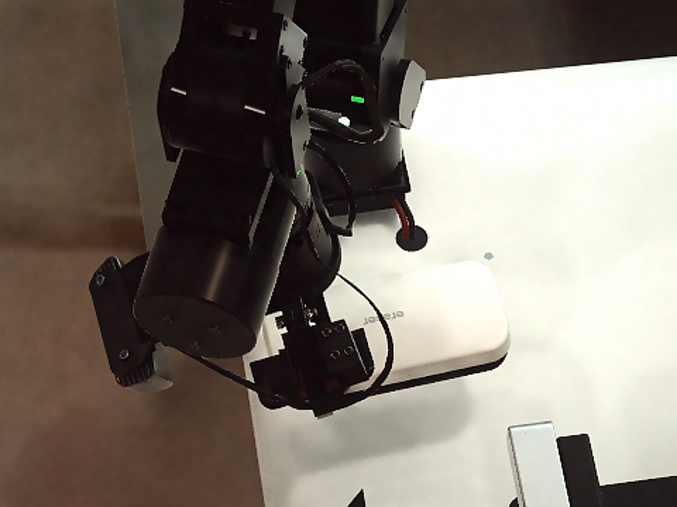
Say how far the surface at (315, 133) is from the surface at (232, 303). Answer in centimetres.
29
I need to know: is the surface at (232, 303) nearer the camera than the surface at (315, 133) is? True or false?
True.
Check: the surface at (43, 448) nearer than 200 cm to camera? True or false?
False.
Who's farther from the camera here, the surface at (267, 258) or the surface at (75, 304)?
surface at (75, 304)
